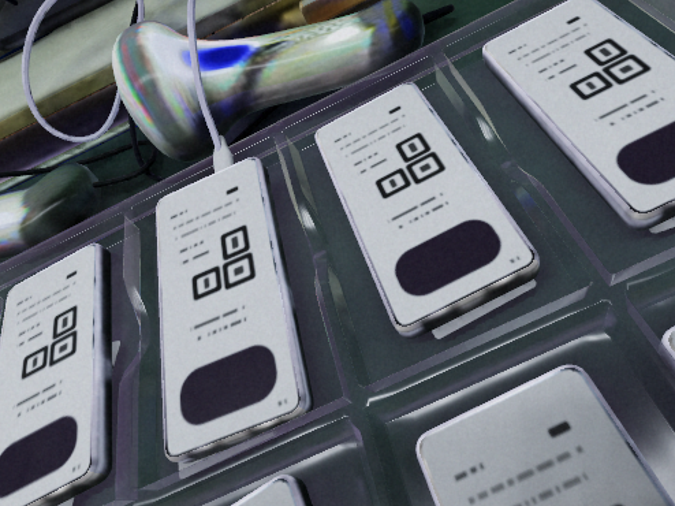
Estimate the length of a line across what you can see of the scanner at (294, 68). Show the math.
Physical size ≈ 12.5 cm
Edges: (203, 89), (423, 40)
Apparent size = √((423 − 203)² + (89 − 40)²) = 225 px
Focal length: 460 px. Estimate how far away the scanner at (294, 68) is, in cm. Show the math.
Depth = focal length × physical size ÷ apparent size = 460 × 12.5 ÷ 225 = 25.6 cm
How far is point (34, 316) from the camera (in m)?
0.24
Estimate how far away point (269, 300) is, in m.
0.20
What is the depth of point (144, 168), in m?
0.30
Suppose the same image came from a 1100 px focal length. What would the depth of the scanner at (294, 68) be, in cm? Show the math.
Depth = focal length × physical size ÷ apparent size = 1100 × 12.5 ÷ 225 = 61.1 cm
